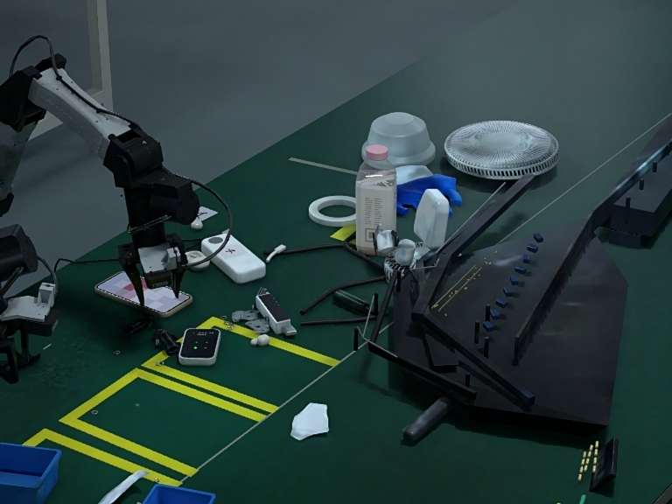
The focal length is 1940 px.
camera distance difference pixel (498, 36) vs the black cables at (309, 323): 3.9 feet.
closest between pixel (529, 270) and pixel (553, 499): Pixel (553, 499).
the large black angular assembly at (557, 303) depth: 10.7 feet.
